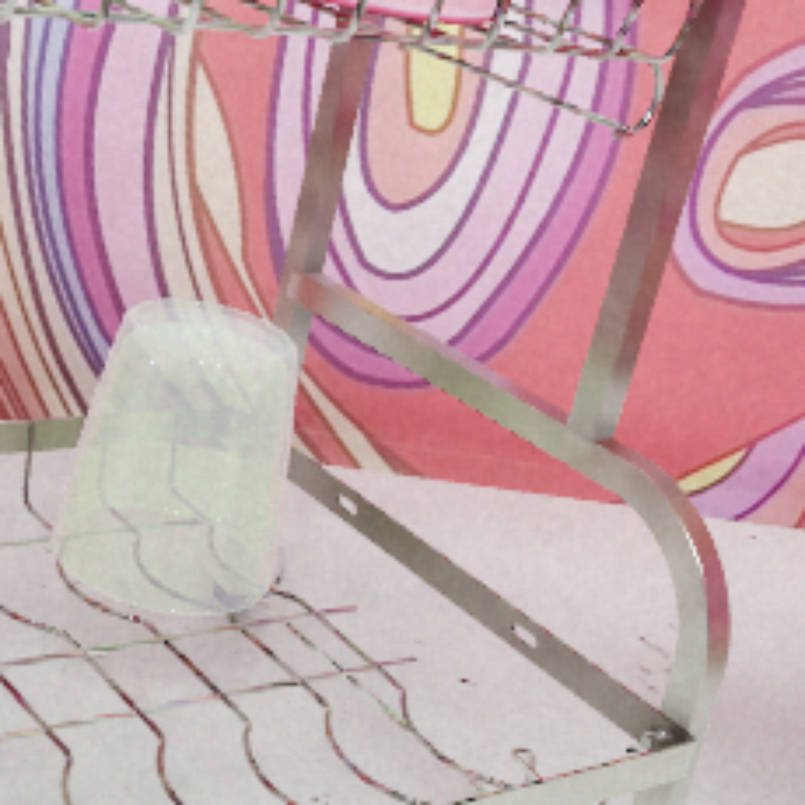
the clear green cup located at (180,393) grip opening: 74 mm
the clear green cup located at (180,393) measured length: 111 mm
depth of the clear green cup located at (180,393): 586 mm
